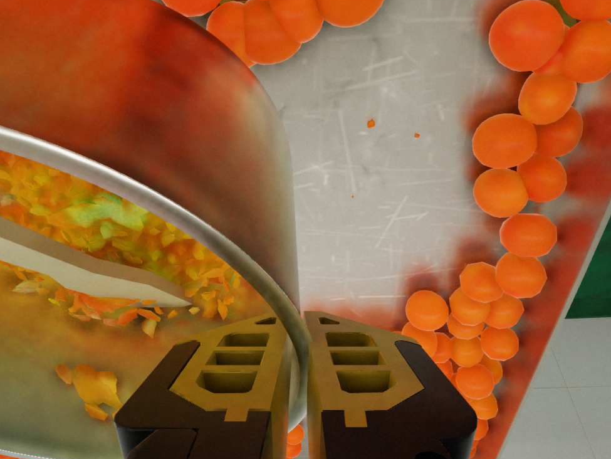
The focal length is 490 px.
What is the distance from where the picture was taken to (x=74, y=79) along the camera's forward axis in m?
0.100

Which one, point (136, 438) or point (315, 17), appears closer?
point (136, 438)

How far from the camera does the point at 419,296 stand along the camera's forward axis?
0.368 m

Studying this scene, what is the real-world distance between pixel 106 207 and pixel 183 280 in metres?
0.051

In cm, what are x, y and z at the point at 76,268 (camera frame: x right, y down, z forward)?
(-6.8, 1.1, 14.6)

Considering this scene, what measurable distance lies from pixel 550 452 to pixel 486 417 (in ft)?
3.875

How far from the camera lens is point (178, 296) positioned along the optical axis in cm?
19.7

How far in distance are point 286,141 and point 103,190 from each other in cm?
6.5

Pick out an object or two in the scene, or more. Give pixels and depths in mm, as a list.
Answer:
- orange ball [534,98]: 244 mm

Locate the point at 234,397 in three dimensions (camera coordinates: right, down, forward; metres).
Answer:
(-0.012, 0.029, 0.086)

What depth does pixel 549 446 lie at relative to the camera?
1394mm

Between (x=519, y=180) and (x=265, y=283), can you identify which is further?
(x=519, y=180)

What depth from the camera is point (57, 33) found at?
0.112 meters

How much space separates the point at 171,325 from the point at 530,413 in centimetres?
153.1

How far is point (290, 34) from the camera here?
0.221 m

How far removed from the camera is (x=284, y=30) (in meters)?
0.220

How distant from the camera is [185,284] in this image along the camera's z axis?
20.8cm

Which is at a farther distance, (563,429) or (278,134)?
(563,429)
